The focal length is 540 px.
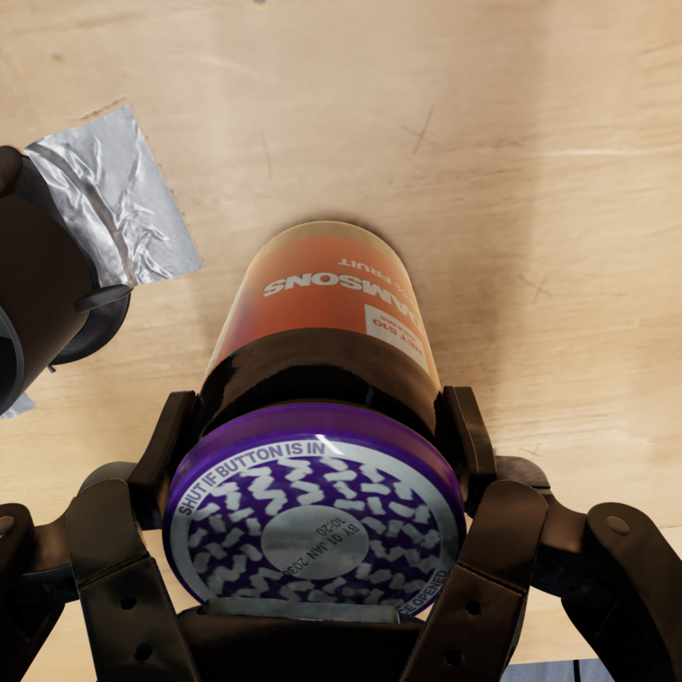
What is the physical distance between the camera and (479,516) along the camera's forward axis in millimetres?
106

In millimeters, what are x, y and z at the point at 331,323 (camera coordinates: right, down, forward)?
(-2, -4, 132)

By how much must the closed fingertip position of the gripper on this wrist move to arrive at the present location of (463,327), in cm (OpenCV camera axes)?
(6.4, -2.4, 9.8)

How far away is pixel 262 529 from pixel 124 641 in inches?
1.52

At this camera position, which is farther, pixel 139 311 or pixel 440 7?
pixel 139 311

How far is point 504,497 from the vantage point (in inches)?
4.32

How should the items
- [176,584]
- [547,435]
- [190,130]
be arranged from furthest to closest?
1. [176,584]
2. [547,435]
3. [190,130]

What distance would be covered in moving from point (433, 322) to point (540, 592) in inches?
8.94

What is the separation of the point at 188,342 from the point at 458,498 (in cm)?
18.3

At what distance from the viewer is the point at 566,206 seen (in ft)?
0.748

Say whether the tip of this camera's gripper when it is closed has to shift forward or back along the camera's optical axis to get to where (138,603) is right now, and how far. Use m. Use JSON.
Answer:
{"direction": "back", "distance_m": 0.074}

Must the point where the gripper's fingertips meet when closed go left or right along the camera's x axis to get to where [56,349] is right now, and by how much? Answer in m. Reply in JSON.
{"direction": "left", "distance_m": 0.108}

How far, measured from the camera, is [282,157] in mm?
217

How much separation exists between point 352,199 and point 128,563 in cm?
16.9

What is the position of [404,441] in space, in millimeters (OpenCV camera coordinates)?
(12, 20, 105)

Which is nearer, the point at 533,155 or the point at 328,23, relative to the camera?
the point at 328,23

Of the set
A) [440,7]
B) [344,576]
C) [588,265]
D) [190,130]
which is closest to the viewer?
[344,576]

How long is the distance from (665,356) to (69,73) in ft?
0.957

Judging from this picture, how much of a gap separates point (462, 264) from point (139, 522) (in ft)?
0.563

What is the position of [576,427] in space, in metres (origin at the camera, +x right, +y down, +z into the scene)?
(0.127, 0.047, 0.290)

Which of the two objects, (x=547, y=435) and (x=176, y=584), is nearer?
(x=547, y=435)

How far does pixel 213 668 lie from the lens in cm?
8.1

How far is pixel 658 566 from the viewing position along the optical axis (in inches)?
3.74

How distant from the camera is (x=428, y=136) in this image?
213 mm

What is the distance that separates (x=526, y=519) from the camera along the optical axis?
10.5 centimetres

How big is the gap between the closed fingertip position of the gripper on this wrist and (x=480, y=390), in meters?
0.141

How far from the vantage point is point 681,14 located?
0.192 meters
